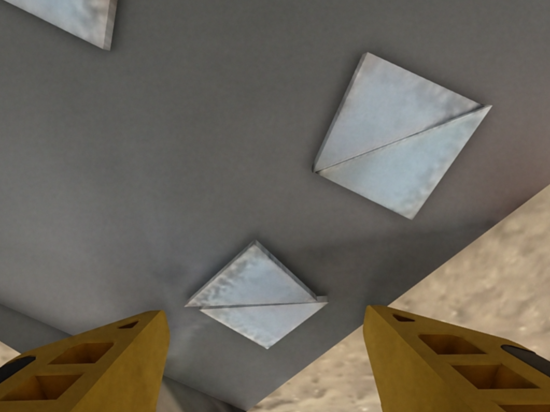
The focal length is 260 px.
> From where this photo was taken, how far away is the spot at (90, 79)? Tell me briefly.
Maybe 6.0 cm.
> From where this photo was taken, how far away is the steel triangle offcut at (264, 271)? Tell me briefly.
Maybe 8.2 cm.
> From where this photo was taken, how far away is the spot at (157, 296)? Tell me briefly.
Maybe 8.8 cm.
> From where this photo was taken, how far away is the spot at (266, 146)? Tell me briefly.
Maybe 7.0 cm.
> From where this photo was taken, how far away is the spot at (458, 190)? Tell me briefly.
Maybe 7.9 cm.
